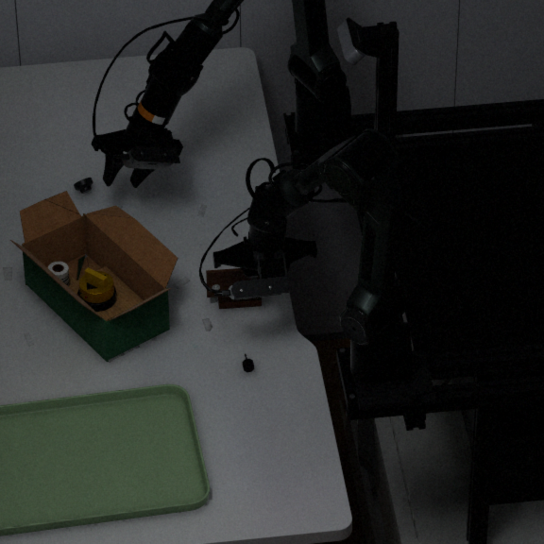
[INFO] the yellow disc aperture needed: 6 cm
[INFO] the carton distance from lens: 453 cm
[INFO] depth of the green tray: 427 cm
[INFO] camera-to-yellow disc distance: 447 cm
